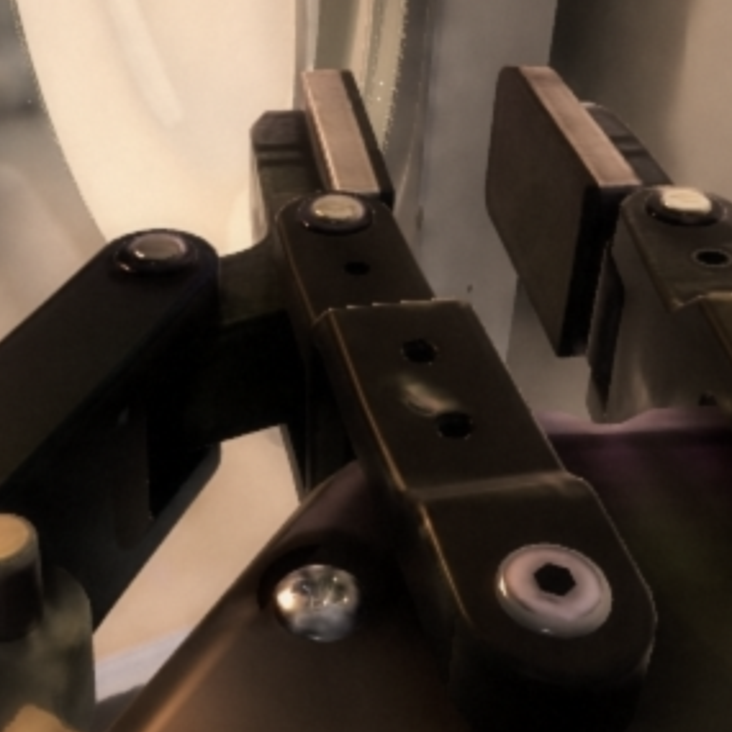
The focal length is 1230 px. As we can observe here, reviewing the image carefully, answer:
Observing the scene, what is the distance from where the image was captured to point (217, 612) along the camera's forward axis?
83 mm

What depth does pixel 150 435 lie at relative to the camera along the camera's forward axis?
0.389 feet

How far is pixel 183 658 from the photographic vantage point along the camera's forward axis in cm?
8.0

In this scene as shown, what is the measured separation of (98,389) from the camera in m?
0.097

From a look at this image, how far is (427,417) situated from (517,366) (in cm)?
21.2

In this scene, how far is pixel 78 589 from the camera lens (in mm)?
90

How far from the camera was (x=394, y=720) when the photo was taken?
7.5 cm

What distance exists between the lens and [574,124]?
14.6 cm

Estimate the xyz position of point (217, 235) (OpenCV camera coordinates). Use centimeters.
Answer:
(-3.5, -3.0, 28.2)

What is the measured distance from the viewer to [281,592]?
8.2 centimetres

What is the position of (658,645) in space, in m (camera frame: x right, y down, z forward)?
(0.018, 0.017, 0.081)

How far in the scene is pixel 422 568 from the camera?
3.02 inches

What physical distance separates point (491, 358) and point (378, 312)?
1.0 centimetres

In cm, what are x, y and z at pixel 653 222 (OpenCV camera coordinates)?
(2.8, -1.4, 12.4)
